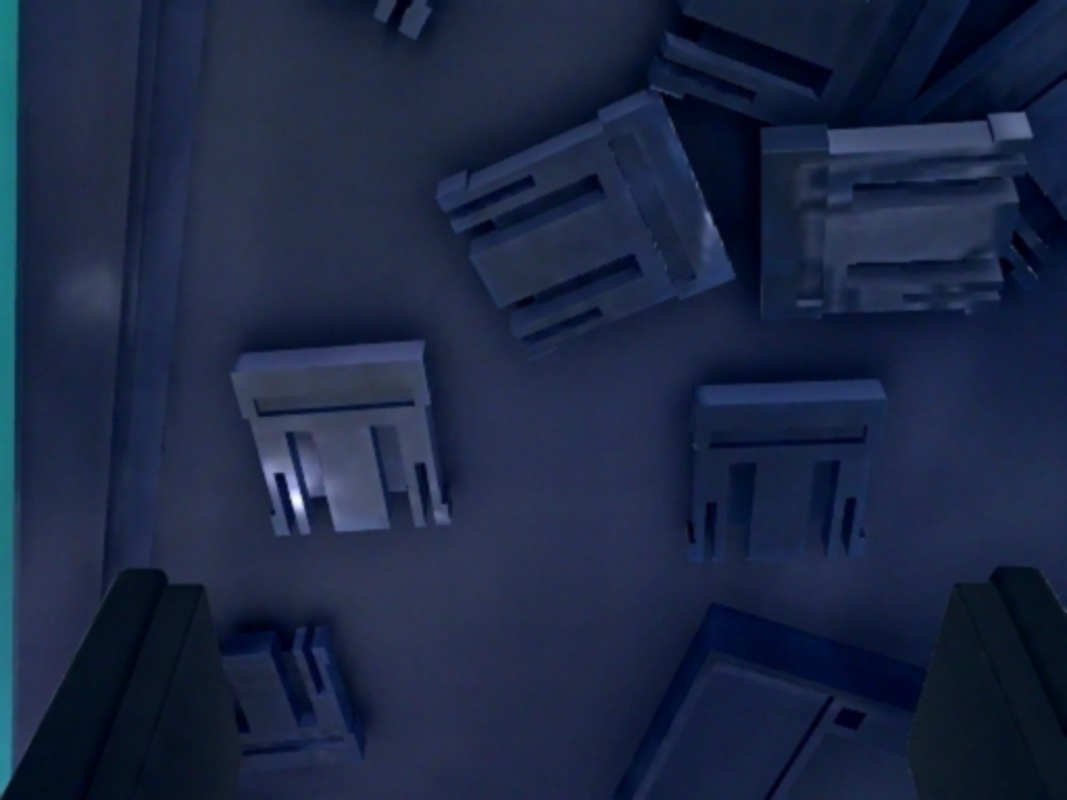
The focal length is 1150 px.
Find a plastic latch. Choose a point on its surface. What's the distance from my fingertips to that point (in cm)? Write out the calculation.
Where the fingertips would meet: at (576, 670), depth ~ 10.0 cm
Plastic latch: at (778, 482), depth ~ 11.7 cm
Forward = object depth - fingertip depth = 11.7 - 10.0 = 1.7 cm
Right of the fingertips ~ 2.1 cm
Down from the fingertips ~ -1.5 cm
Distance = sqrt(forward**2 + right**2 + down**2) = sqrt(1.7**2 + 2.1**2 + (-1.5)**2) = 3.1 cm
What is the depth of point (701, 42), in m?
0.094
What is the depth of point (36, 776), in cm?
7.7
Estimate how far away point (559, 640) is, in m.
0.136
